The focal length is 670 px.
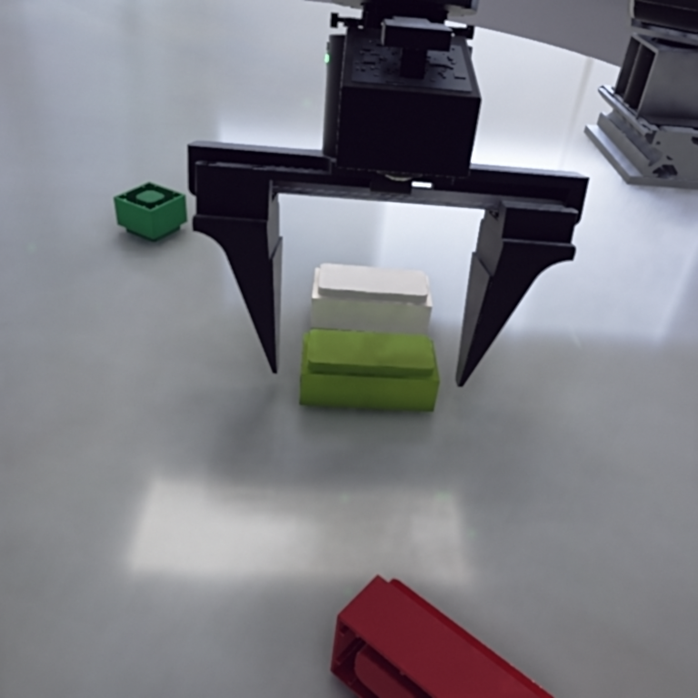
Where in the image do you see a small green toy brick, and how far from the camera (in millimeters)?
[141,212], 409 millimeters

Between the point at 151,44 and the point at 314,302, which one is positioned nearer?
the point at 314,302

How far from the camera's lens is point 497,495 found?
0.908ft

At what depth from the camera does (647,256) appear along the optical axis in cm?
46.0

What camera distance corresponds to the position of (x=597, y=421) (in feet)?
1.05

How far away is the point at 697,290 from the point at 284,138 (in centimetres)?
35.6

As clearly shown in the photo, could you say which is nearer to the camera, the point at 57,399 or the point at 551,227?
the point at 551,227

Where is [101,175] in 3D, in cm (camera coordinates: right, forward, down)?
(-18.5, 49.8, -13.0)

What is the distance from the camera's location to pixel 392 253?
1.432 ft

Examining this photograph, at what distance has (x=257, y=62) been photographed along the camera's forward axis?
2.570 ft

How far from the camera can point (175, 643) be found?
0.22 m

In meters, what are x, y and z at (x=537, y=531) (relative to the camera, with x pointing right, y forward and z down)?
(0.075, 0.264, 0.072)

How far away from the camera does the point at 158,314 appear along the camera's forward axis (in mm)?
361

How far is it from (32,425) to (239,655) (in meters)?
0.14

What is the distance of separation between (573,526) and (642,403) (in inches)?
3.83

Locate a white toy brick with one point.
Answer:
[371, 290]

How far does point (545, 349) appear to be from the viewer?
36.3 cm

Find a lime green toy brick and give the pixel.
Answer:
(334, 377)

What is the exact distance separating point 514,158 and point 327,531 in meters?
0.44

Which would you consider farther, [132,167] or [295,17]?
[295,17]
